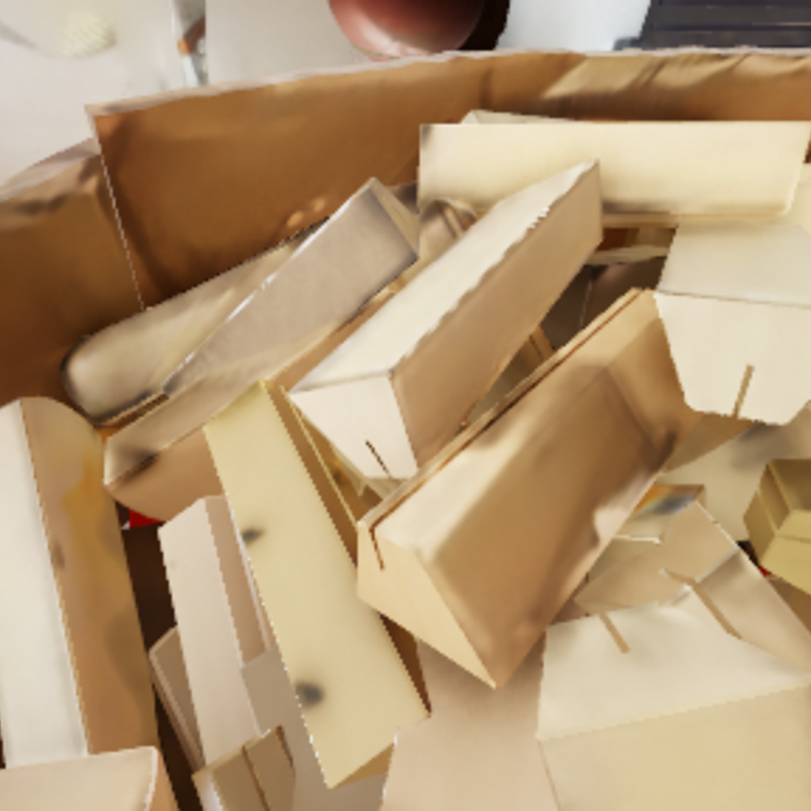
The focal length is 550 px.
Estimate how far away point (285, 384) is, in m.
0.152
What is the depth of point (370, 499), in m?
0.173
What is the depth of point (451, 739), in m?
0.083
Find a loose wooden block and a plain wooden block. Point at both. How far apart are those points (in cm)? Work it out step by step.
Loose wooden block: at (761, 344), depth: about 9.0 cm
Plain wooden block: at (466, 544), depth: about 7.7 cm
Offset in the image plane: about 5.9 cm
Depth offset = 9.0 - 7.7 = 1.3 cm
Straight-line distance = sqrt(offset in the image plane^2 + depth offset^2) = sqrt(5.9^2 + 1.3^2) = 6.0 cm
